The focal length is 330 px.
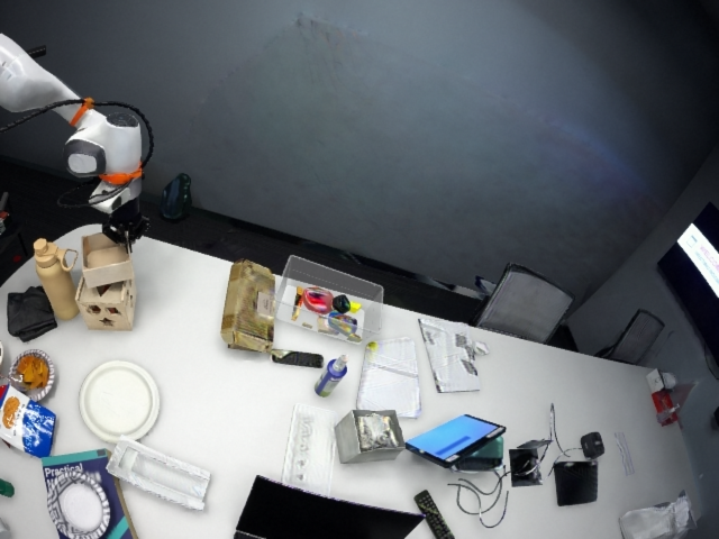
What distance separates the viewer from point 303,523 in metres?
0.523

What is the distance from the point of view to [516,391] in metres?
1.135

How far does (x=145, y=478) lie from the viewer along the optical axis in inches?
19.88

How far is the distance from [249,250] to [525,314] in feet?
5.651

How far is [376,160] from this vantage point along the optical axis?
1.911 meters

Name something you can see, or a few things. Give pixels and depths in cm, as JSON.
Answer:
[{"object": "black remote", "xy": [434, 512], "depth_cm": 69.4}, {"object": "clear plastic bin", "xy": [309, 270], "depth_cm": 106.6}, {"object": "white paper plate", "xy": [115, 414], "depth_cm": 59.0}, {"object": "patterned bowl", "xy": [72, 498], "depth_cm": 38.1}, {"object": "spray bottle", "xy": [325, 390], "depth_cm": 83.0}, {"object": "black square slab", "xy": [582, 486], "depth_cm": 85.5}]

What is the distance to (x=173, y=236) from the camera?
1.974 m

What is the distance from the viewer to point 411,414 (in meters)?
0.905

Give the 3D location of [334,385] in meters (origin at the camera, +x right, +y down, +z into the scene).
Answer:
(-0.065, 0.298, 0.813)

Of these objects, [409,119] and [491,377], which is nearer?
[491,377]

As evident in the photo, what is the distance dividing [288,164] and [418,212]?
905 millimetres

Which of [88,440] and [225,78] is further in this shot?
[225,78]

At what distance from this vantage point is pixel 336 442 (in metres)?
0.782

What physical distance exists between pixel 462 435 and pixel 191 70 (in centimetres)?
212.0

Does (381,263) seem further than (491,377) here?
Yes

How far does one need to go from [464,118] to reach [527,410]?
5.055 ft

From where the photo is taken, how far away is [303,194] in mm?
2086

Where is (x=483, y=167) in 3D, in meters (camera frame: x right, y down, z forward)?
(0.780, -0.638, 1.913)
